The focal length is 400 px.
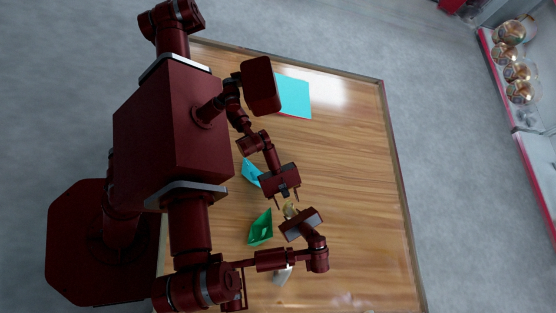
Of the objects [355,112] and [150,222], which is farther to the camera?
[355,112]

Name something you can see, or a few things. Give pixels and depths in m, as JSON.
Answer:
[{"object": "green paper boat", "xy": [264, 233], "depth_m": 1.561}]

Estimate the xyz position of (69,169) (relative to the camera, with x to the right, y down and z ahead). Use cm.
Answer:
(-107.2, 6.8, 203.9)

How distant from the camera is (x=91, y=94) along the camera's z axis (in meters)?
2.260

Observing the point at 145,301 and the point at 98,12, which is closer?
the point at 145,301

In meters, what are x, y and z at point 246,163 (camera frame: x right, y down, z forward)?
(-0.128, 0.029, 1.632)

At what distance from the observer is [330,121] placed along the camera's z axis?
1968mm

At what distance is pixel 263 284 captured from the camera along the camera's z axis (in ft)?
4.880

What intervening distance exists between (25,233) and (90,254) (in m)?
0.403

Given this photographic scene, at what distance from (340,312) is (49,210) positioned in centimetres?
129.7

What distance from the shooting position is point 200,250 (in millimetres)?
877

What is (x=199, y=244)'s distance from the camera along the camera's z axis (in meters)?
0.869

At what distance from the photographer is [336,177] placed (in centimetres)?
183.2

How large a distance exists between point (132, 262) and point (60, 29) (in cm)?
151.6

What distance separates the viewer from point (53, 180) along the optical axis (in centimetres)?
199.0

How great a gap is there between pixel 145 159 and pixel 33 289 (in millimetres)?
1258

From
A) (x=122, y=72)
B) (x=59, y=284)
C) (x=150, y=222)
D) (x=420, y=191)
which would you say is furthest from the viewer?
(x=420, y=191)

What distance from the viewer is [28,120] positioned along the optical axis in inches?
81.44
